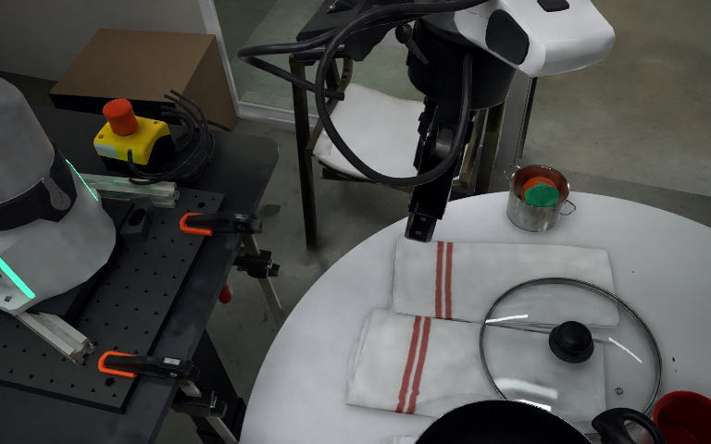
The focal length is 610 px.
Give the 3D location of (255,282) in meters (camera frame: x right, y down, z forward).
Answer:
(-0.302, 0.182, 1.830)

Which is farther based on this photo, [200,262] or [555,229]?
[555,229]

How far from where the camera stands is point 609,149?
2.11m

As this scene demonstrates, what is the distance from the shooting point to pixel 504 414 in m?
0.75

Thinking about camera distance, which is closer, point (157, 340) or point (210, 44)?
point (157, 340)

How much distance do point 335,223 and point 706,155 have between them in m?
1.28

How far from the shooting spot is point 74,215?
67.2 centimetres

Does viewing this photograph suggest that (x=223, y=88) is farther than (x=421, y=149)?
Yes

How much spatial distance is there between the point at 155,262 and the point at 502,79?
0.51 meters

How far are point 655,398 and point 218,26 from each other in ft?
5.75

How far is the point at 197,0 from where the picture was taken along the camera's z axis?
199.1 cm

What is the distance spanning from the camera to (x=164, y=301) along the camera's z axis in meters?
0.72

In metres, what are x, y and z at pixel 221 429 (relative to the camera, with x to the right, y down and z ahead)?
(-0.169, 0.263, 0.770)

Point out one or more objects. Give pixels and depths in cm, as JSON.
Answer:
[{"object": "small silver pot", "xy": [545, 216], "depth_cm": 97.2}, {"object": "red button", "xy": [121, 115], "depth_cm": 80.7}, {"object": "white towel", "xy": [432, 360], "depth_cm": 86.2}]

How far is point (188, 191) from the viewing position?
32.52 inches

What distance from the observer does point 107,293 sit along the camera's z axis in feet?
2.39

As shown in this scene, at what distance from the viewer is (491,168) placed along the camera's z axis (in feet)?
5.25

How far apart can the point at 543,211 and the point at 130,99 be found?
134.6 cm
